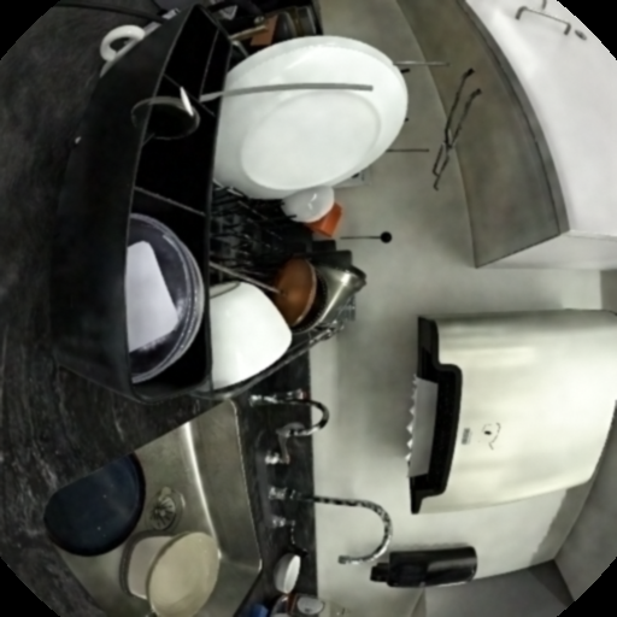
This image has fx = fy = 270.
1. What's the camera depth reading for the cream plate near <184, 568>?
32.6 centimetres
2. Distance of the brown disc near <287, 292> from the lens?
32.5 centimetres
3. Can you tell if the small white bowl near <307, 209> is closer to the camera than the spot at pixel <340, 253>? Answer yes or no.
yes
4. closest to cam between the spot at pixel <53, 428> and the spot at pixel <215, 521>?
the spot at pixel <53, 428>
5. Which is the more faraway one, the spot at pixel <142, 133> or the spot at pixel <369, 240>?
the spot at pixel <369, 240>
6. Give me the range from the camera to the spot at pixel <423, 540>.
49.8 centimetres
7. I need to know if the spot at pixel <283, 452> is closer than 90 centimetres to the camera. Answer yes or no.
yes
